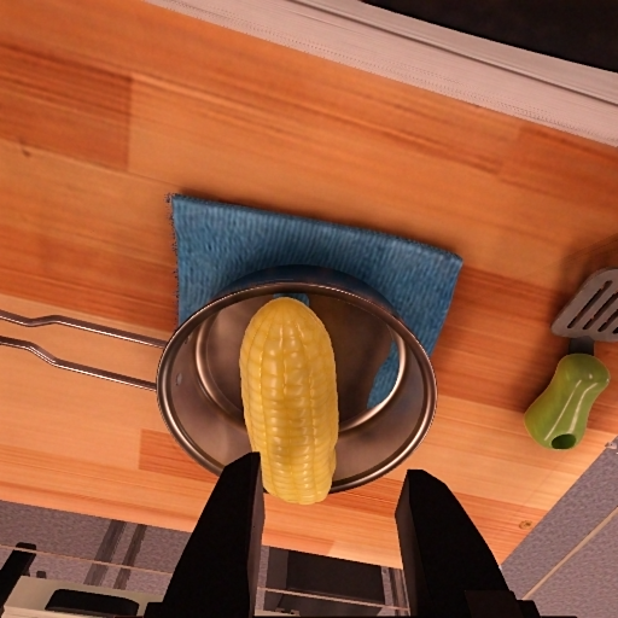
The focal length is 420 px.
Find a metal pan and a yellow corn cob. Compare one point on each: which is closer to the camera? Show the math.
Metal pan: at (379, 439), depth ≈ 17.4 cm
Yellow corn cob: at (284, 340), depth ≈ 11.9 cm
Depths: 11.9 < 17.4
Answer: yellow corn cob
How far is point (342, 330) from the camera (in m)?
0.164
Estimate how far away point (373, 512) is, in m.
0.232
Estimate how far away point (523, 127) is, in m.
0.132
